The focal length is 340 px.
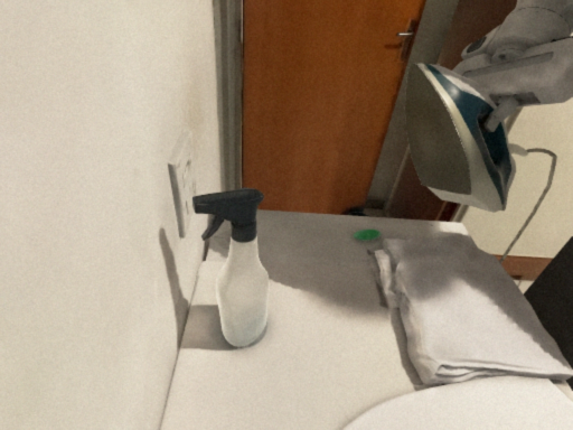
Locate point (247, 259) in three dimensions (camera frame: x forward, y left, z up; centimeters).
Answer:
(40.7, 4.6, -5.2)

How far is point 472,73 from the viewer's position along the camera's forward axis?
1.772 ft

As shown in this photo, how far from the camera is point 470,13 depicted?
1.41 meters

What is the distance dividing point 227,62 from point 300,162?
0.58 metres

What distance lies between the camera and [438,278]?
0.58m

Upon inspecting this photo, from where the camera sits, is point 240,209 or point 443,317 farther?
point 443,317

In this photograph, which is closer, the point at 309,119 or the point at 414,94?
the point at 414,94

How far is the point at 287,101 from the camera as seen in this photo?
148.8cm

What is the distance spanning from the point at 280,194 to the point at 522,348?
54.69 inches

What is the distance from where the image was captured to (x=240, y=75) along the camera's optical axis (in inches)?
53.72

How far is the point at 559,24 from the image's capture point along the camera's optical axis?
456 mm

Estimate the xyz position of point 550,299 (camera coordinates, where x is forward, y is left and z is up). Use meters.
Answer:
(0.688, -0.527, -0.169)

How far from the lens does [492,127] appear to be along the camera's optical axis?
1.559 ft

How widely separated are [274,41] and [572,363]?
130.4 centimetres

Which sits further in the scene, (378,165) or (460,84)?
(378,165)

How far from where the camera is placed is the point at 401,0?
52.20 inches

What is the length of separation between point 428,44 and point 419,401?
167.9cm
